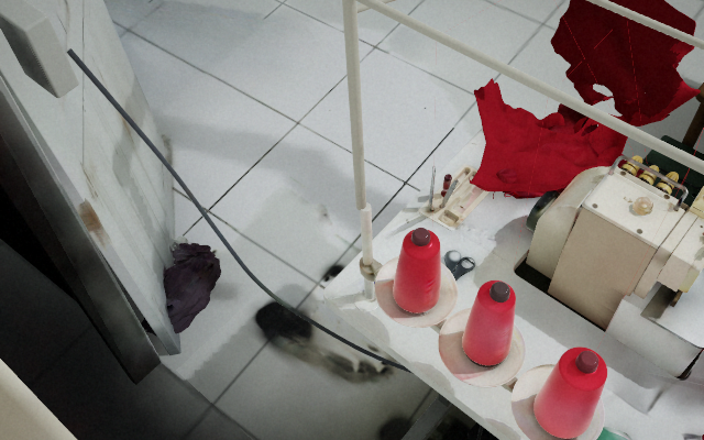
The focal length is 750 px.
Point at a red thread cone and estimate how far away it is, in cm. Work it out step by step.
Pixel: (480, 341)
Edges: (468, 317), (513, 330)
Size in pixels = √((513 - 468)² + (330 - 317)²) = 47 px
Real size ≈ 6.1 cm
Depth = focal length · real size / size in pixels = 750 · 6.1 / 47 = 97.3 cm
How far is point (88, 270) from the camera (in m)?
1.586
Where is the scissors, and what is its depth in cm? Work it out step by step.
Pixel: (457, 260)
Edges: (451, 250), (466, 272)
Size in pixels = √((466 - 451)² + (272 - 250)²) = 27 px
Real size ≈ 4.8 cm
Depth = focal length · real size / size in pixels = 750 · 4.8 / 27 = 133.3 cm
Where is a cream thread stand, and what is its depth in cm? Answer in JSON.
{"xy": [523, 416], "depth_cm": 101.3}
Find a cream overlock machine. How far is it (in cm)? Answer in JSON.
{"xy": [613, 265], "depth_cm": 112.9}
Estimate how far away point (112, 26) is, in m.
2.090
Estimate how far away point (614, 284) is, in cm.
114.4
